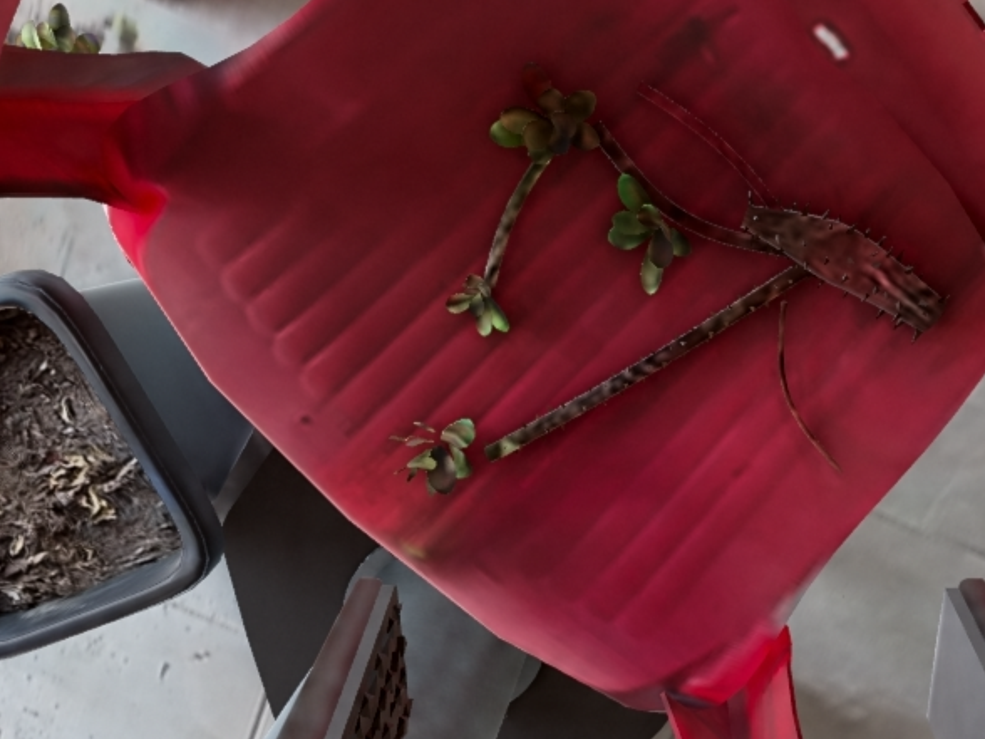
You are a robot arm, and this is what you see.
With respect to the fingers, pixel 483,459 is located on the left.
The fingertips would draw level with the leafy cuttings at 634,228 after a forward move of 41.4 cm.
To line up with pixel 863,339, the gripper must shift right.
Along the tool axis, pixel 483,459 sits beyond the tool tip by 40.0 cm.
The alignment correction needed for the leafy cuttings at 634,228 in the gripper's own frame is 0.3 cm to the left and 4.6 cm down.
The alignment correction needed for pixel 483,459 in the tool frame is 8.9 cm to the left and 17.7 cm down.
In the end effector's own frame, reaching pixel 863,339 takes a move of 12.1 cm to the right, 10.4 cm down and 40.2 cm forward.
